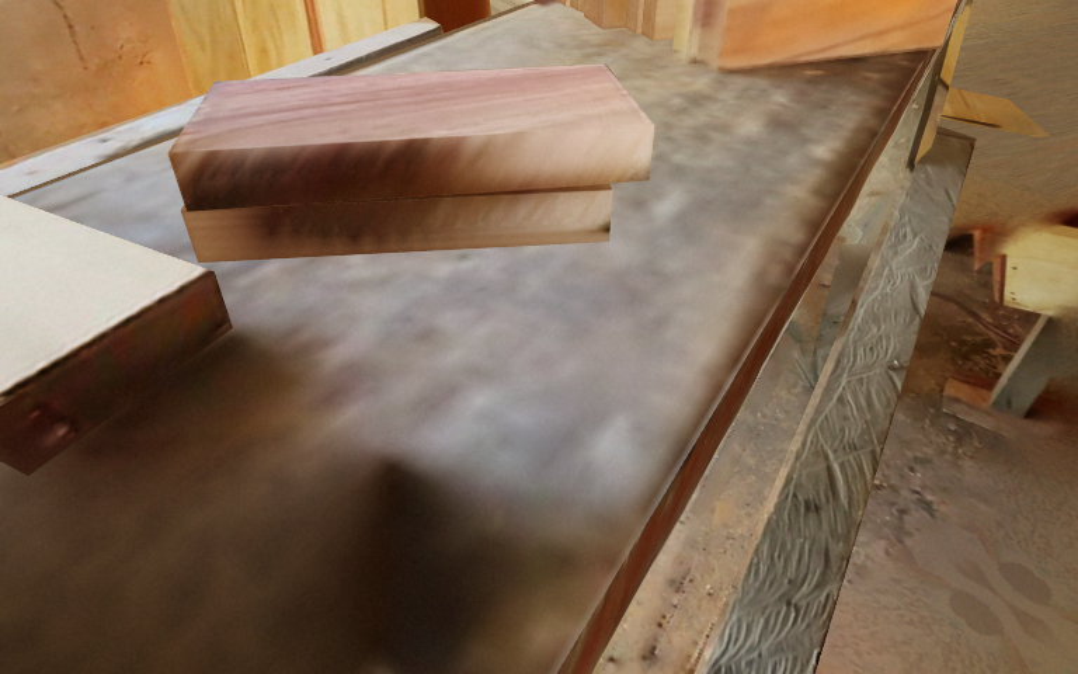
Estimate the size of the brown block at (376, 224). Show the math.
Physical size ≈ 15.9 cm
Opposite edges: (188, 234), (611, 212)
Size in the image = sqrt((611 - 188)^2 + (234 - 212)^2) = 424 px
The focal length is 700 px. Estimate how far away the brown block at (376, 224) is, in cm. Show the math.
Depth = focal length * physical size / size in the image = 700 * 15.9 / 424 = 26.2 cm
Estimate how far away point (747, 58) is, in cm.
45.7
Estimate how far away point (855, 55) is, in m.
0.481
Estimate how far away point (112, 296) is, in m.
0.208
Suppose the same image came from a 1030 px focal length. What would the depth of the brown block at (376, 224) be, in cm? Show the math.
Depth = focal length * physical size / size in the image = 1030 * 15.9 / 424 = 38.6 cm
